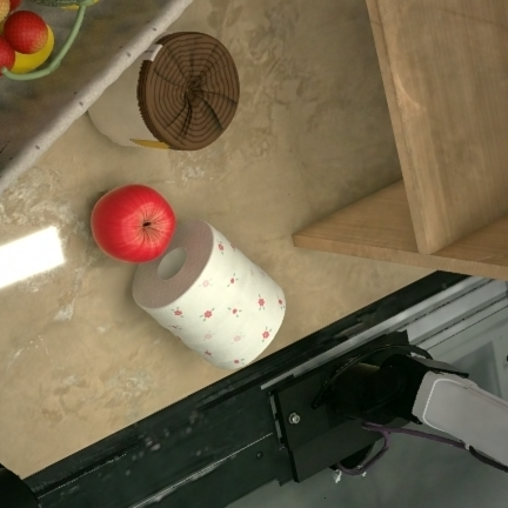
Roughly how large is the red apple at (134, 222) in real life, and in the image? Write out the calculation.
Physical size: about 7.9 cm
Endpoints: (104, 252), (162, 195)
Size in pixels = sqrt((162 - 104)^2 + (252 - 195)^2) = 81 px
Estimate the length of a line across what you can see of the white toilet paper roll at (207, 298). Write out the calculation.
Physical size: about 10.9 cm
Endpoints: (175, 337), (245, 256)
Size in pixels = sqrt((245 - 175)^2 + (337 - 256)^2) = 107 px
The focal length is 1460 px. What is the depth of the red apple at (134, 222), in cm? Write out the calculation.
Depth = focal length * physical size / size in pixels = 1460 * 7.9 / 81 = 142.4 cm
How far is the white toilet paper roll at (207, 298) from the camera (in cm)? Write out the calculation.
Depth = focal length * physical size / size in pixels = 1460 * 10.9 / 107 = 148.7 cm
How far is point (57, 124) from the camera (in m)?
1.216
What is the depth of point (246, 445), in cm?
161.1
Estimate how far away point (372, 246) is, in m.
1.520
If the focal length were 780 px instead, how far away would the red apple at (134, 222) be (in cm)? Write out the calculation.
Depth = focal length * physical size / size in pixels = 780 * 7.9 / 81 = 76.1 cm
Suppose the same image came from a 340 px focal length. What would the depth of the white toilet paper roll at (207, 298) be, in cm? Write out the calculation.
Depth = focal length * physical size / size in pixels = 340 * 10.9 / 107 = 34.6 cm
